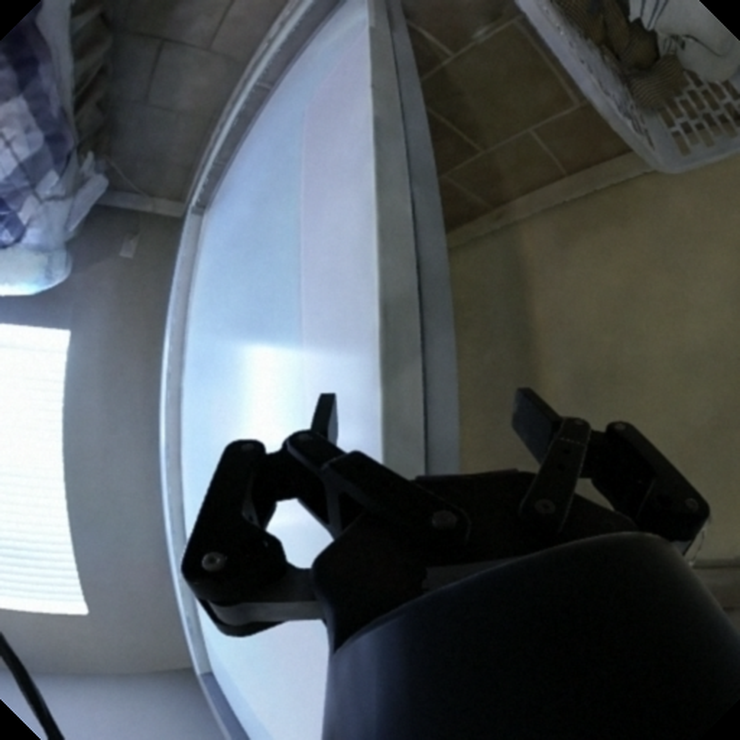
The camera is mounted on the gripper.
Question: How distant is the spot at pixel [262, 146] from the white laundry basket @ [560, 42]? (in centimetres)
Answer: 50.2 cm

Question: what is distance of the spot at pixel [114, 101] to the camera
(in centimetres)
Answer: 72.1 cm

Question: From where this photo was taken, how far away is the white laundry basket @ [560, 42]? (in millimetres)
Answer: 246 mm

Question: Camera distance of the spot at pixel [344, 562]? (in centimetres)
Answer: 6.4 cm

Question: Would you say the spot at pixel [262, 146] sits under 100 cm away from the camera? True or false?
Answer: True

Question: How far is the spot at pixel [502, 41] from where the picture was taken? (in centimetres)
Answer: 42.0 cm

